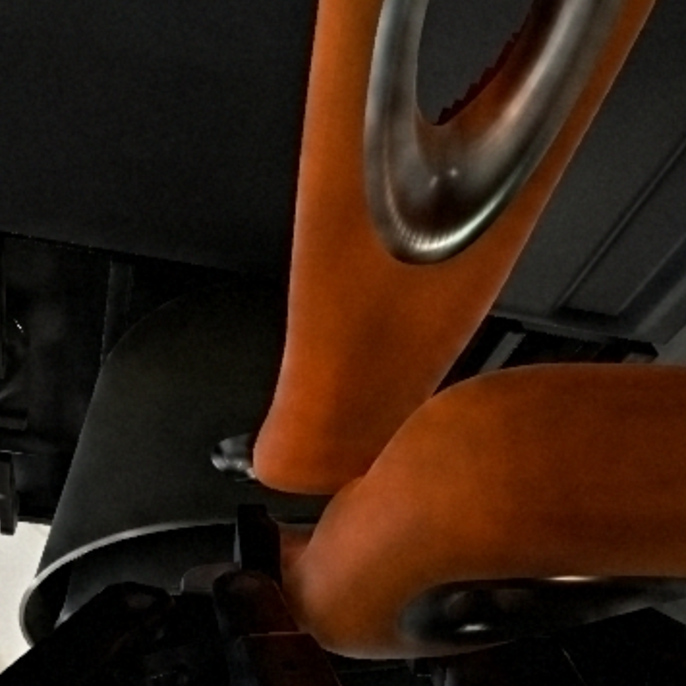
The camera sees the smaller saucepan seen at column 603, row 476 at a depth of 0.046 m.
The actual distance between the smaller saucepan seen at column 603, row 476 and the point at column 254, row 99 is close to 0.228 m.
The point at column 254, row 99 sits 0.250 m from the camera.
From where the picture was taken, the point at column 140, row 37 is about 0.230 m away.
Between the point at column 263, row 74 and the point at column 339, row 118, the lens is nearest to the point at column 339, row 118.
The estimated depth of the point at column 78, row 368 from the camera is 0.404 m.
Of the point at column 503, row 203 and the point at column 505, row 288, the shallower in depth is the point at column 503, row 203.
